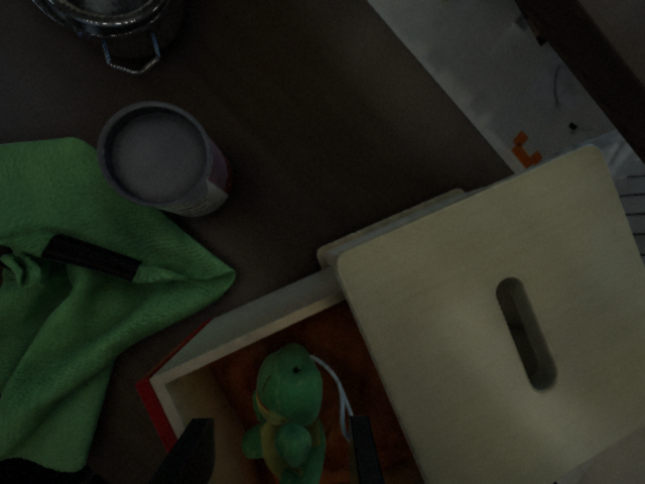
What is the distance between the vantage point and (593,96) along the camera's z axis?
0.12 metres

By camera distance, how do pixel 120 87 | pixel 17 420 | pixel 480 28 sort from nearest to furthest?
pixel 17 420 < pixel 120 87 < pixel 480 28

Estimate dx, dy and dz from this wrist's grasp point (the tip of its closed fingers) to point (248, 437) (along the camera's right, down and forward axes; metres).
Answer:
(-0.024, 0.029, 0.034)

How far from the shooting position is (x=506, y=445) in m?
0.12

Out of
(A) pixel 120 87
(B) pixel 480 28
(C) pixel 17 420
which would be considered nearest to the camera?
(C) pixel 17 420

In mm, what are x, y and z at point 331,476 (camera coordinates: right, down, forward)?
(5, 132, 135)

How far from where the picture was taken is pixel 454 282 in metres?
0.11

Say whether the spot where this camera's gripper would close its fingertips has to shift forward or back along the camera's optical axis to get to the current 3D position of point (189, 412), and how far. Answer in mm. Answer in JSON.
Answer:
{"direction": "forward", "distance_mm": 20}

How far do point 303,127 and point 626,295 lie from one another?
0.24 m

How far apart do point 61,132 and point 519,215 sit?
321mm

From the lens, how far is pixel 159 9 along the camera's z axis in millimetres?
199

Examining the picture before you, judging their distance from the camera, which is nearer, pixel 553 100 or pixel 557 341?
pixel 557 341

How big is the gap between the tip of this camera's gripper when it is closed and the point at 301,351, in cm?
3.6

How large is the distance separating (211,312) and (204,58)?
8.50 inches

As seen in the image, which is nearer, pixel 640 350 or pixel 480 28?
pixel 640 350

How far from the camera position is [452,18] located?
38.61 inches

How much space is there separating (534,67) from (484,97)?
10.90 inches

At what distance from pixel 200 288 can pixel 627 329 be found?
10.50 inches

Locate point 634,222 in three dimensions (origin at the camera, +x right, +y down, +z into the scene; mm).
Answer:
(566, -36, 435)

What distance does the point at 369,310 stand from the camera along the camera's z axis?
10.8 centimetres

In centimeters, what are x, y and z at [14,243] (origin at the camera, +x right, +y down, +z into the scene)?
(-18.5, 0.1, 14.4)

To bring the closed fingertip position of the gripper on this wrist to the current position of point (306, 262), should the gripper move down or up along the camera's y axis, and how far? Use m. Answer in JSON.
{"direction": "up", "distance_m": 0.058}

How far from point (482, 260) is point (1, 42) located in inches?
14.59

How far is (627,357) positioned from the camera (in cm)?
12.4

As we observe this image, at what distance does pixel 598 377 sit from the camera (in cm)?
12.2

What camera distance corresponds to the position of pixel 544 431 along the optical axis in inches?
4.64

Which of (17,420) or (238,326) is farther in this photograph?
(17,420)
